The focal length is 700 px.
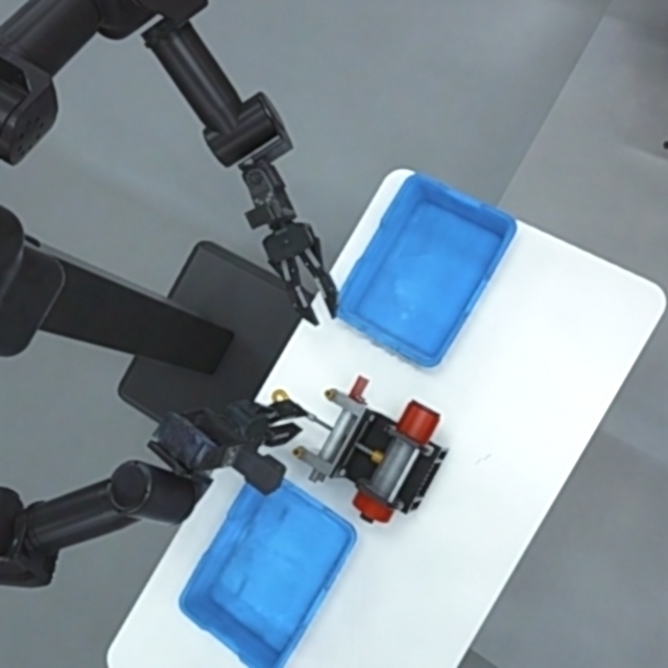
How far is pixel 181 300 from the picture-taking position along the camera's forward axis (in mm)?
2159

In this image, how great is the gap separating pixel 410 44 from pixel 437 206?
1159 millimetres

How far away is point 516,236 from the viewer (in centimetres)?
134.6

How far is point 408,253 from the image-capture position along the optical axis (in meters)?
1.400

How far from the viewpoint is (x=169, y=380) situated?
2.122 metres

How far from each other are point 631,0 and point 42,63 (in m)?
1.896

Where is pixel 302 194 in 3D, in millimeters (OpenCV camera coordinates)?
(-106, -465, 2332)

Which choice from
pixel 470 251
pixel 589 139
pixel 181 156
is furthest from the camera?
pixel 181 156

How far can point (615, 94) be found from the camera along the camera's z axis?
209.0cm

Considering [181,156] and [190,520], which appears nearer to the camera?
[190,520]

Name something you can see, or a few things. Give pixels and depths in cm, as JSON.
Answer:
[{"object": "winch", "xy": [400, 478], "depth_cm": 113.6}, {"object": "grey metal cylinder", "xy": [335, 435], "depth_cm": 119.1}, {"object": "blue bin", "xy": [421, 317], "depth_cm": 136.9}]

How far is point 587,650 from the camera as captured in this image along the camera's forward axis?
1.848 meters

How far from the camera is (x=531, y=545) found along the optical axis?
6.344ft

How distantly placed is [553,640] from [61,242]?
6.886ft

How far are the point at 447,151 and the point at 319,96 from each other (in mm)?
497

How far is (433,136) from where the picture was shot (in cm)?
223.3

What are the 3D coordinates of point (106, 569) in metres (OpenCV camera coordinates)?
(-0.745, 0.773, 2.293)

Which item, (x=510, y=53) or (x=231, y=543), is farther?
(x=510, y=53)
